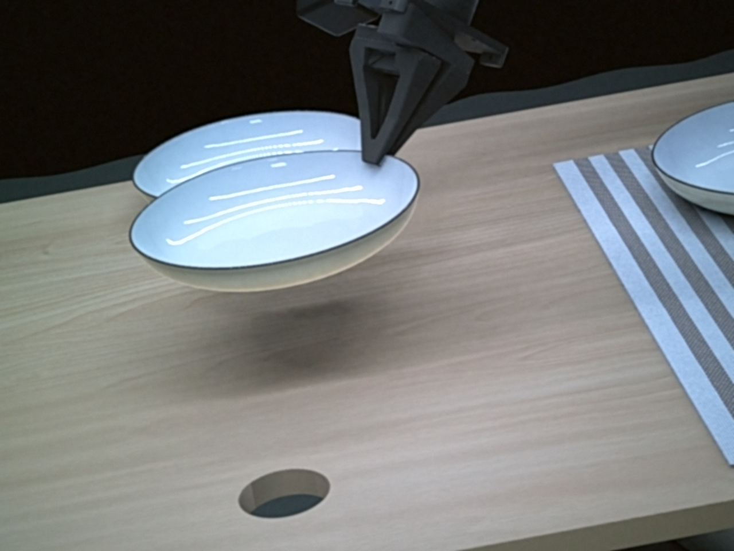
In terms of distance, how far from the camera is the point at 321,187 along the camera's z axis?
1.229 m

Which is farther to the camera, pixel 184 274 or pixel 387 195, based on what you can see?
pixel 387 195

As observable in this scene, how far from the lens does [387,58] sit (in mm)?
1207

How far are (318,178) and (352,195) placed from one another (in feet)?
0.104

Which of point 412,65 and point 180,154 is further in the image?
point 180,154

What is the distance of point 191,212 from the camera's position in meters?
1.216

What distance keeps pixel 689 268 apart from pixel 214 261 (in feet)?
0.970

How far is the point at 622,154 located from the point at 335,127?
0.227 m

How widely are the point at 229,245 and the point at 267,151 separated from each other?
0.305 meters

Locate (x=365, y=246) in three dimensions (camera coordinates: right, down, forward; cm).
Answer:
(-0.1, -1.7, 109.7)

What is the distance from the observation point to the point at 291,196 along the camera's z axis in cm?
123.1

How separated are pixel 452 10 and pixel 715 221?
22.4 cm

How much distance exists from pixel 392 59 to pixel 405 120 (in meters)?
0.040

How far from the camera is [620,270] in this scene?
1201 mm

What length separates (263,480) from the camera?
1.042m

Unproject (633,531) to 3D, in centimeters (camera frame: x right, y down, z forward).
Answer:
(13.3, 12.8, 95.1)

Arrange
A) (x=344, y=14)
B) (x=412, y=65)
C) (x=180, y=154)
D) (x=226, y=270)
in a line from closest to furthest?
1. (x=226, y=270)
2. (x=412, y=65)
3. (x=344, y=14)
4. (x=180, y=154)

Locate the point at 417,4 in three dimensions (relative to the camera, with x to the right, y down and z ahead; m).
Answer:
(0.031, -0.166, 1.167)

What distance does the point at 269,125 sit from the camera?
4.869 feet

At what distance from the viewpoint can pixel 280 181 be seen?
1.238 meters

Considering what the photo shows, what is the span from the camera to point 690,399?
3.416ft

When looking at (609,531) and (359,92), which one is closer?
(609,531)

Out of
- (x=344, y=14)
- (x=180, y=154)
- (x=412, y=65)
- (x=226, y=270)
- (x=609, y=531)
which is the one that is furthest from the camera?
(x=180, y=154)
